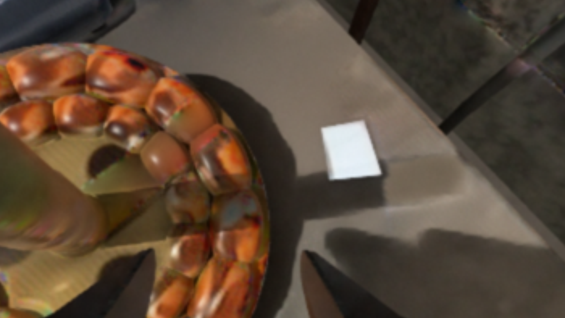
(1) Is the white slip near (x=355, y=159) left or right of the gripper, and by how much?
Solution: Probably 2.1 in to the right.
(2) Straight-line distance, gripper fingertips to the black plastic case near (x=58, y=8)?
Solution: About 6.0 in from the black plastic case near (x=58, y=8).
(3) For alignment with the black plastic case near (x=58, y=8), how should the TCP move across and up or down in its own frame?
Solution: To line the gripper up with the black plastic case near (x=58, y=8) in its own frame, it should move 3.1 in to the left and 2.5 in up.
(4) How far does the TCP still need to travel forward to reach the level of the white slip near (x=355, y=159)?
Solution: Still 3.0 in.
